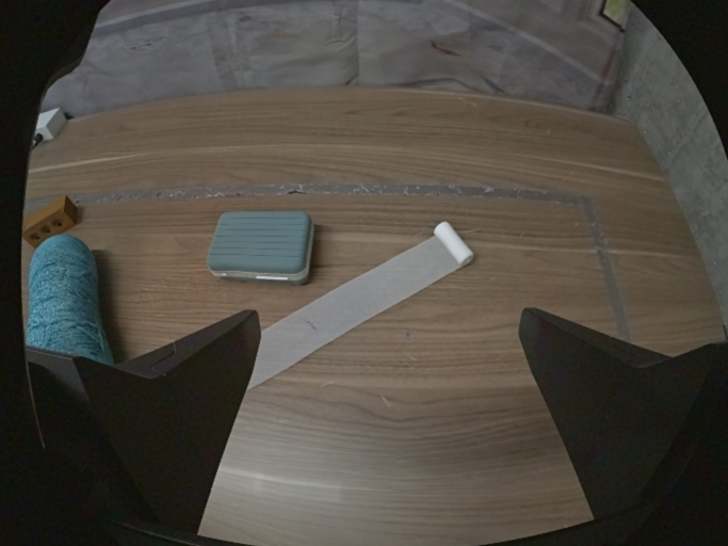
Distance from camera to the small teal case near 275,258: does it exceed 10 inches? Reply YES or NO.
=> YES
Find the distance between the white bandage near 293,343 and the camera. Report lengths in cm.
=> around 38.1 centimetres
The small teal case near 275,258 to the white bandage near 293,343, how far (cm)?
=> around 9.3 centimetres
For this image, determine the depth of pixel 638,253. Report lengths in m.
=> around 0.425 metres
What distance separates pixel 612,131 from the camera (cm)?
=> around 55.8 centimetres
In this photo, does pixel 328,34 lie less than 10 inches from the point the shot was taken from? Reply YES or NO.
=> NO
